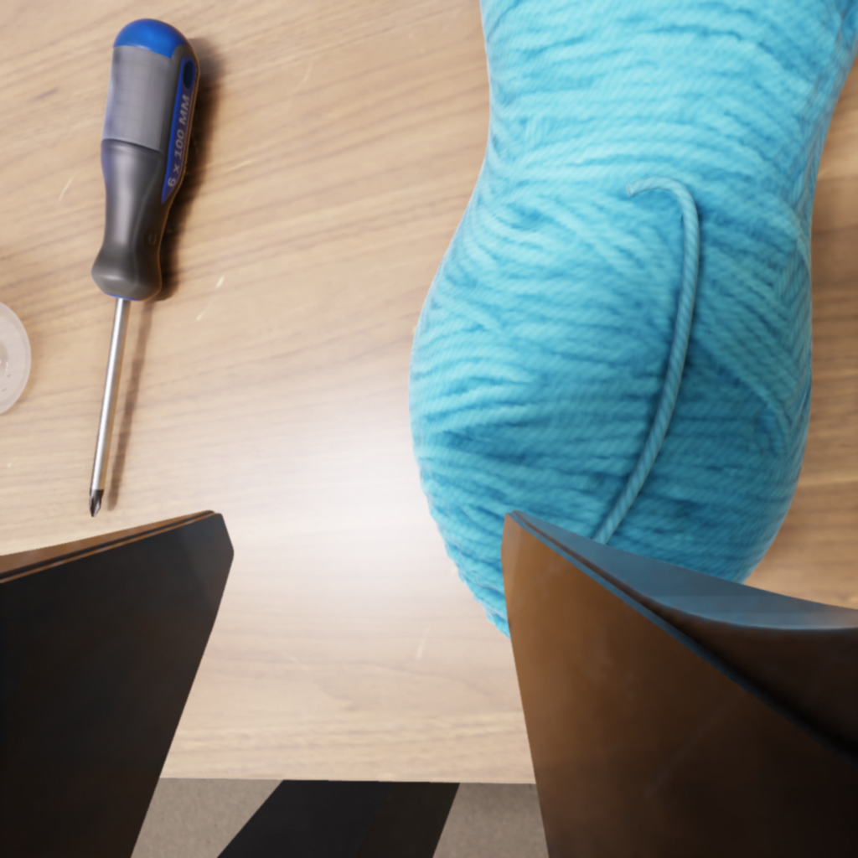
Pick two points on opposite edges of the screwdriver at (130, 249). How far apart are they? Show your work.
Physical span ≈ 21.2 cm
Edges: (96, 515), (161, 21)
Span in the image = √((161 - 96)² + (515 - 21)²) = 498 px
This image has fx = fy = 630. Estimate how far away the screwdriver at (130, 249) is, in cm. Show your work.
Depth = focal length × physical span / span in the image = 630 × 21.2 / 498 = 26.8 cm
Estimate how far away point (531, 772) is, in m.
0.251
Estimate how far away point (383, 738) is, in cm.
26.7
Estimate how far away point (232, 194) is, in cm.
27.9
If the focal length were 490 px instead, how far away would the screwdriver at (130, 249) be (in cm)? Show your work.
Depth = focal length × physical span / span in the image = 490 × 21.2 / 498 = 20.9 cm
